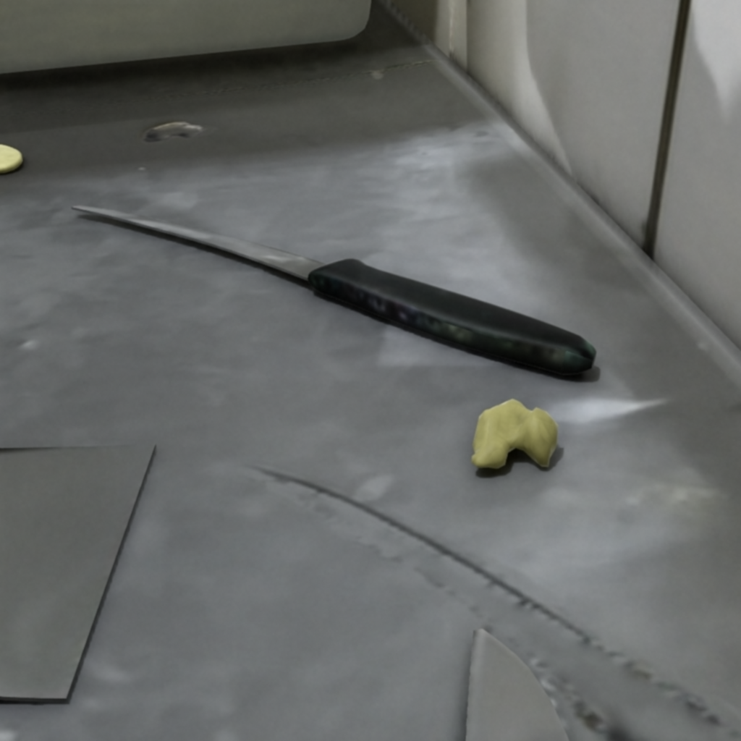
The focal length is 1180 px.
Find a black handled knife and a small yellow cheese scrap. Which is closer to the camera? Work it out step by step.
Black handled knife: at (407, 302), depth ~ 38.0 cm
Small yellow cheese scrap: at (522, 433), depth ~ 31.9 cm
Compare the depths: 31.9 < 38.0
Answer: small yellow cheese scrap
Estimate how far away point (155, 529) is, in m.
0.300
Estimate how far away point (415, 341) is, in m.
0.379
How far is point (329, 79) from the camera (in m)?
0.599
